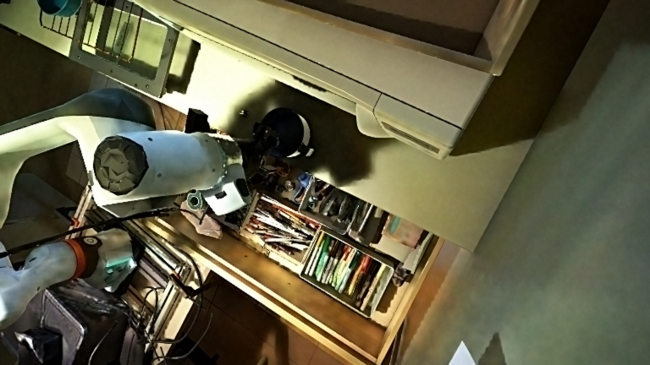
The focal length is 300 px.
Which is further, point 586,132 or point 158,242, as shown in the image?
point 158,242

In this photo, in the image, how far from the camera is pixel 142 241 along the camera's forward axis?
1.027m

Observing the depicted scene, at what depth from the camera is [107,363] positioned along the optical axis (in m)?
1.140

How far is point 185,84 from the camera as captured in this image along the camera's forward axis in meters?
0.796

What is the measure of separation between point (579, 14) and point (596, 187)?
42.6 centimetres

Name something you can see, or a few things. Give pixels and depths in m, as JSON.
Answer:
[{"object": "marker", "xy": [355, 292], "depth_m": 0.822}]

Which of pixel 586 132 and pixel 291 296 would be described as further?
pixel 291 296

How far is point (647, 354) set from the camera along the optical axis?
14.9cm

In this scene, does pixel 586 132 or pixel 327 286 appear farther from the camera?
pixel 327 286

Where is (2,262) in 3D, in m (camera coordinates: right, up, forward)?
(-0.769, -0.191, 0.727)

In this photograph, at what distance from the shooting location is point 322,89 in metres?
0.400

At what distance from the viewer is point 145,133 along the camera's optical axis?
1.186ft

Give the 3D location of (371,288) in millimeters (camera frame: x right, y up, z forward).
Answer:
(123, -279, 800)

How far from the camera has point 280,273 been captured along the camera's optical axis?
91.3 cm

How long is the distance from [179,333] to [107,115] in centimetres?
90.8

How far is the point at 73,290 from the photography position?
993mm

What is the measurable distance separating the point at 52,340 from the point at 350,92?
3.757 ft

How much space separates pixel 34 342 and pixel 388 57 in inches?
48.28
